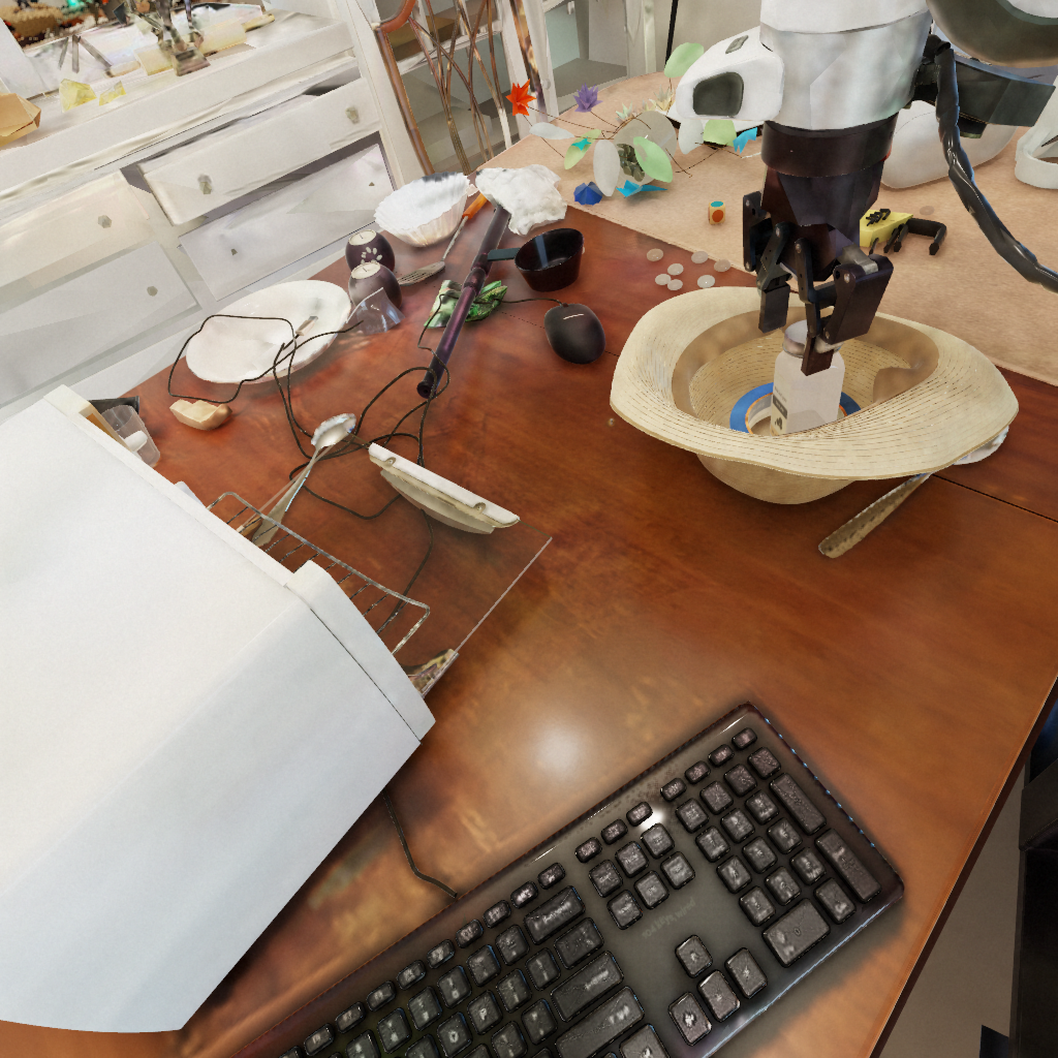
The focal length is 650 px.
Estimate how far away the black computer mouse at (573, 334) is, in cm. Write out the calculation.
True span ~ 6.2 cm
Edge pixels: (550, 346), (600, 321)
Span in the image = sqrt((600 - 550)**2 + (346 - 321)**2) = 56 px
Distance = focal length * true span / span in the image = 650 * 6.2 / 56 = 72.0 cm
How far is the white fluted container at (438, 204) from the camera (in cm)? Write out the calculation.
True span ~ 13.8 cm
Edge pixels: (388, 232), (468, 188)
Span in the image = sqrt((468 - 388)**2 + (232 - 188)**2) = 91 px
Distance = focal length * true span / span in the image = 650 * 13.8 / 91 = 98.6 cm
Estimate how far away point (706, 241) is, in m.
0.847
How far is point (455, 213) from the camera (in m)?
0.952
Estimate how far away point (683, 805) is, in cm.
39.8
